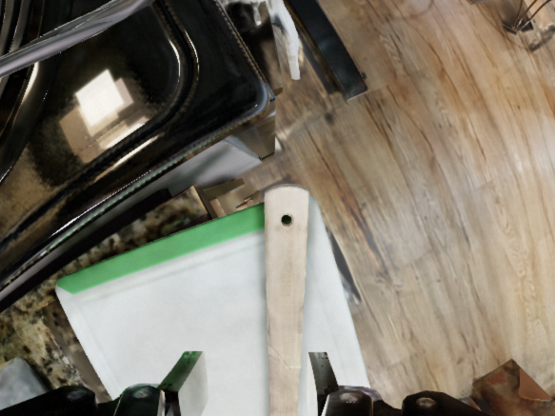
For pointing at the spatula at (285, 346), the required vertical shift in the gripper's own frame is down.
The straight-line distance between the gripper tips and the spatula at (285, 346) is 10 centimeters.
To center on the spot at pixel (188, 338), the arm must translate left.
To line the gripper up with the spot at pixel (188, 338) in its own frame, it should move 5 centimeters to the left and 2 centimeters down.
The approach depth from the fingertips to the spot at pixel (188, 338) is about 10 centimeters.
